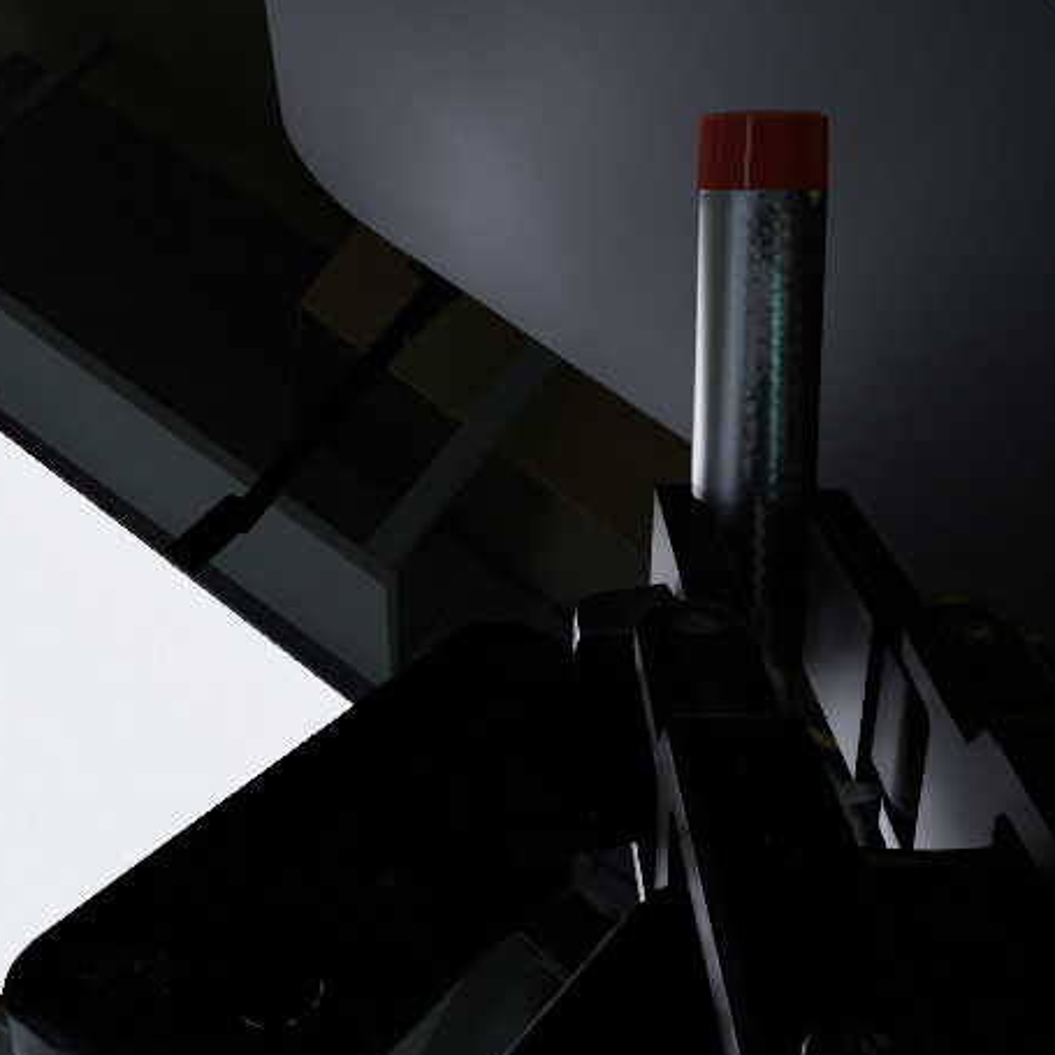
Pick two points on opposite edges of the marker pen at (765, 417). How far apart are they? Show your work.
Physical size ≈ 1.6 cm
Edge pixels: (691, 416), (818, 418)
Apparent size = √((818 − 691)² + (418 − 416)²) = 127 px
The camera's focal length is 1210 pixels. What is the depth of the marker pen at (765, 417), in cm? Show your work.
Depth = focal length × physical size / apparent size = 1210 × 1.6 / 127 = 15.2 cm
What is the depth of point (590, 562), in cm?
181.8
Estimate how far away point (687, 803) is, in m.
0.090
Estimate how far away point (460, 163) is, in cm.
51.8
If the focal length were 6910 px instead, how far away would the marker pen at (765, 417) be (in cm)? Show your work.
Depth = focal length × physical size / apparent size = 6910 × 1.6 / 127 = 87.1 cm
